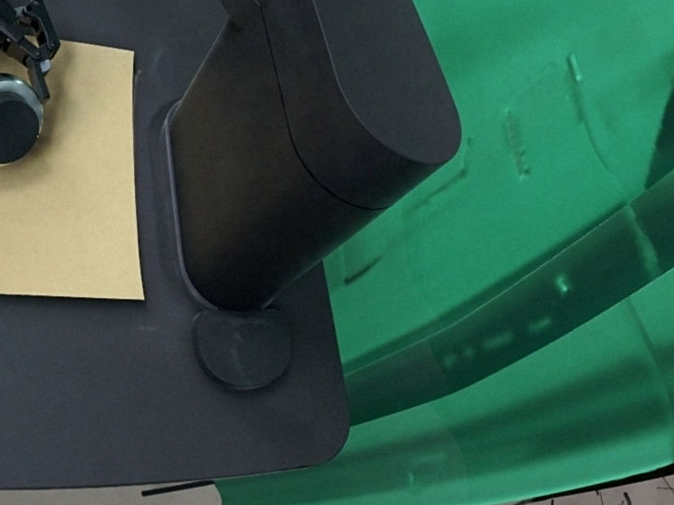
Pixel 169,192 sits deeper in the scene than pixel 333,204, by 19 centimetres.
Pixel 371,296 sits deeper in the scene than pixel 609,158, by 25 centimetres.
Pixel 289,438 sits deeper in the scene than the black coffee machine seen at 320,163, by 18 centimetres.
